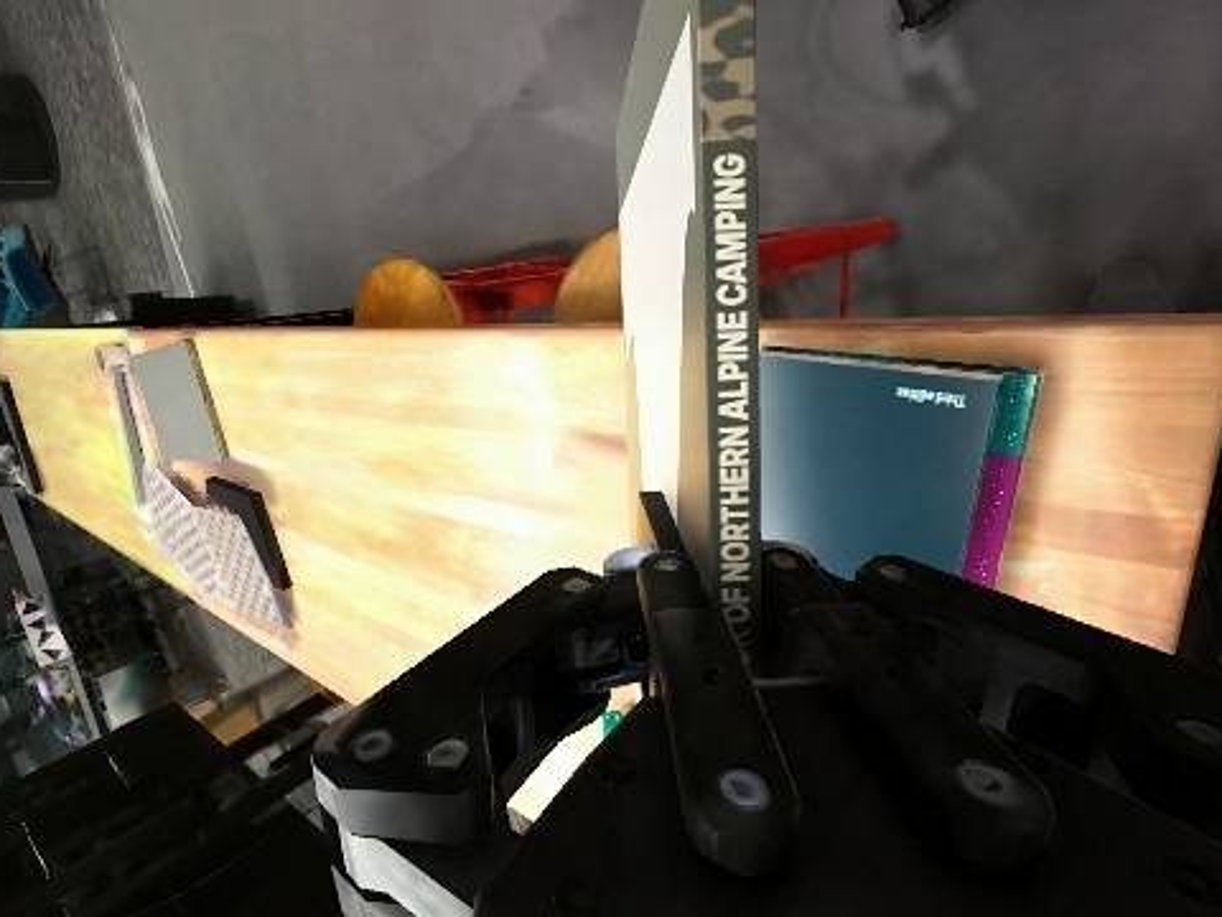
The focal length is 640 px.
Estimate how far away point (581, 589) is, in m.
0.116
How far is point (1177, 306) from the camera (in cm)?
98.6
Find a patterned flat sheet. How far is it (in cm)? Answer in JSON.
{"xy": [248, 584], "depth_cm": 112.6}
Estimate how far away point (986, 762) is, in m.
0.071
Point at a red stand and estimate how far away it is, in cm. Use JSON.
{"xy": [836, 243], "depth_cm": 101.1}
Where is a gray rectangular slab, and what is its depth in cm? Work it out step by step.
Position in the image: (174, 398)
Endpoints: (161, 346), (197, 460)
Size in pixels = √((197 − 161)² + (460 − 346)²) = 120 px
Real size ≈ 20.5 cm
Depth = focal length × real size ÷ size in pixels = 640 × 20.5 ÷ 120 = 109.3 cm
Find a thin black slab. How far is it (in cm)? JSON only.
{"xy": [238, 495], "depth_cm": 105.6}
